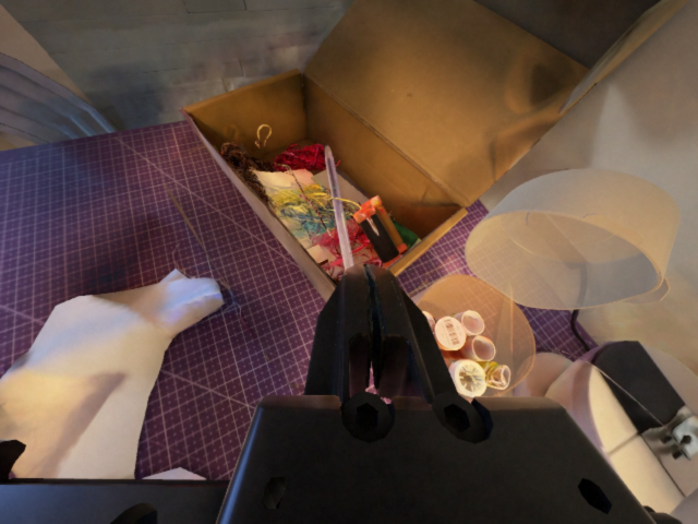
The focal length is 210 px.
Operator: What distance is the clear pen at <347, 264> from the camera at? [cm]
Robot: 16.5 cm
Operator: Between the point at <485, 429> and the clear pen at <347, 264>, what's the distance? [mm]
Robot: 144 mm
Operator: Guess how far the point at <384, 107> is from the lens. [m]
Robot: 0.177 m
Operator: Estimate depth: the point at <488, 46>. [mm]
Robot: 157 mm
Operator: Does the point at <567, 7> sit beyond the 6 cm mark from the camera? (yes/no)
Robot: Yes
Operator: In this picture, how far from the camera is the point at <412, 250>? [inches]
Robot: 5.4 in
